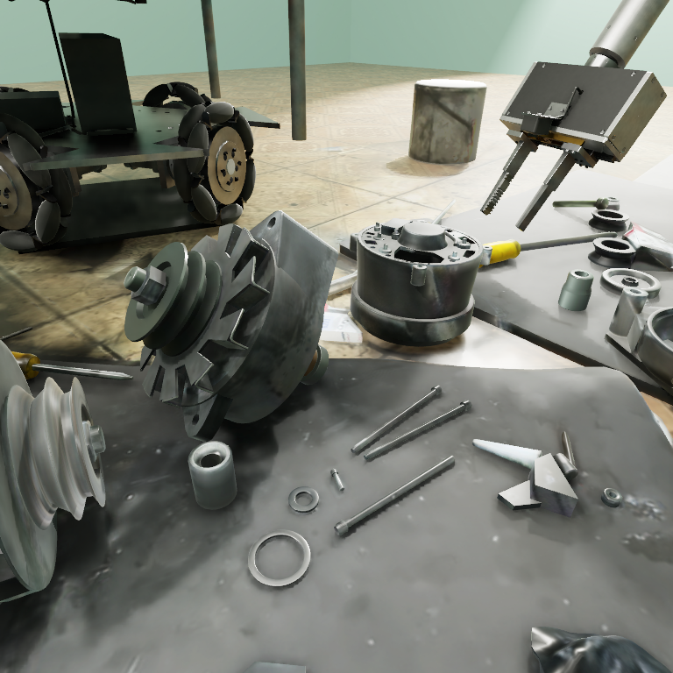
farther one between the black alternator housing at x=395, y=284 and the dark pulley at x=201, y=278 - the black alternator housing
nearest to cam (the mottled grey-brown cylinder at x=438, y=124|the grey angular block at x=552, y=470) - the grey angular block
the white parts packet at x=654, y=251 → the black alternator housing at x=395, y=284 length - 15.3 inches
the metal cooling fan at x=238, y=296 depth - 12.5 inches
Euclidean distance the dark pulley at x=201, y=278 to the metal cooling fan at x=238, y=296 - 1.1 inches
